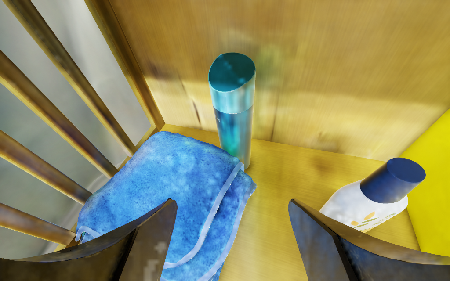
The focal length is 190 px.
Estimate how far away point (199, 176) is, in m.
0.226
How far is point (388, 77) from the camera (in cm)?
21.5
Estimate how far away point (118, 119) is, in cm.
100.5
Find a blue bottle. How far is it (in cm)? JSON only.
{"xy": [233, 125], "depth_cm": 23.0}
